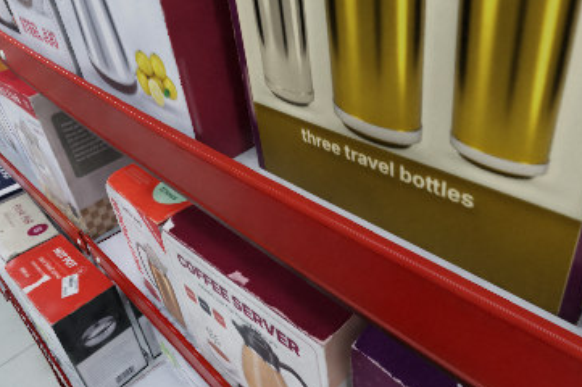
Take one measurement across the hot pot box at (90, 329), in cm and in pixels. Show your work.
Real size ≈ 30.8 cm
Edges: (40, 243), (123, 386)
Size in pixels = √((123 - 40)² + (386 - 243)²) = 165 px
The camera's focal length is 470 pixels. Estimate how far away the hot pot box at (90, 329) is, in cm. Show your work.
Depth = focal length × real size / size in pixels = 470 × 30.8 / 165 = 87.7 cm
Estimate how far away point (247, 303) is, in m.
0.355
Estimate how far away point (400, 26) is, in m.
0.160
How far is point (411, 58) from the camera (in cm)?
16.2
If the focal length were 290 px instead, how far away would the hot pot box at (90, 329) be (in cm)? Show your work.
Depth = focal length × real size / size in pixels = 290 × 30.8 / 165 = 54.1 cm
